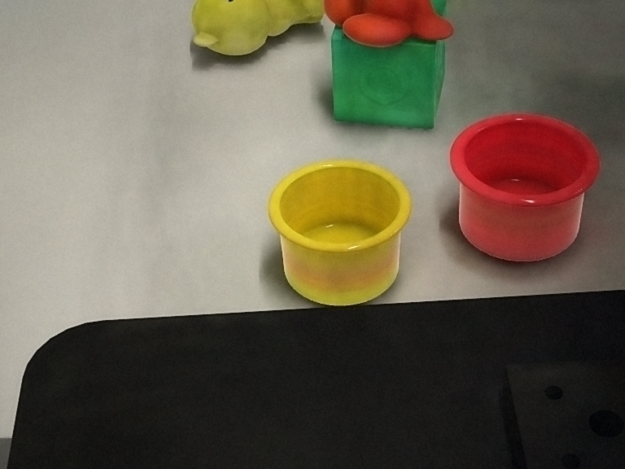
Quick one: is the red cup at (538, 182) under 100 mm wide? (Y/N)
Y
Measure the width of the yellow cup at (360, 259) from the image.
About 53 mm
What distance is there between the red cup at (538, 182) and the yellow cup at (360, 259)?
About 122 mm
